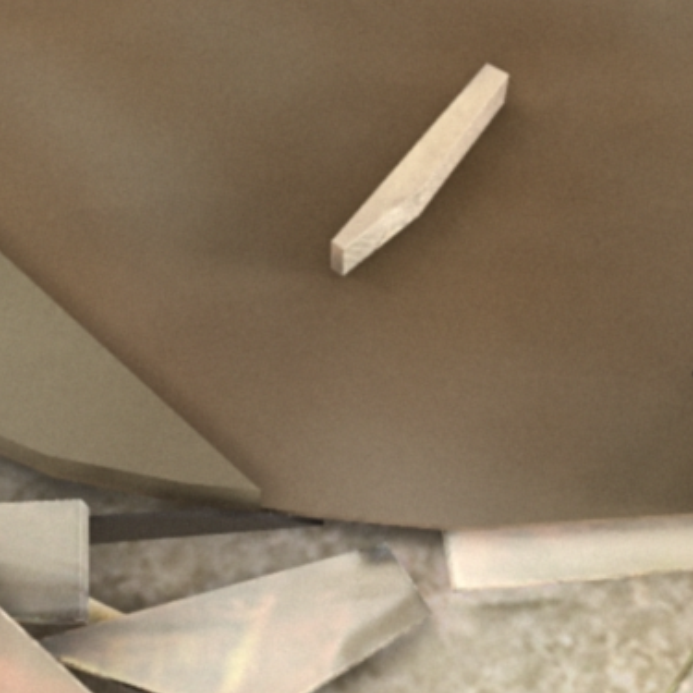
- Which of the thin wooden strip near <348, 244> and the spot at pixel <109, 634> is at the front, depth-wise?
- The spot at pixel <109, 634>.
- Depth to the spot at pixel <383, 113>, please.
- 47.6 centimeters.
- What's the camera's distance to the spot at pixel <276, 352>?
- 40.8 centimeters.
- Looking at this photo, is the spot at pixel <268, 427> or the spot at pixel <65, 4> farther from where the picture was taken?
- The spot at pixel <65, 4>.
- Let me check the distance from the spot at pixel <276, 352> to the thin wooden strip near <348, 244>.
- 4.8 centimeters.
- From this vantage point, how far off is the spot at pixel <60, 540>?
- 34.4 centimeters.
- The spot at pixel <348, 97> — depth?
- 48.1 centimeters.
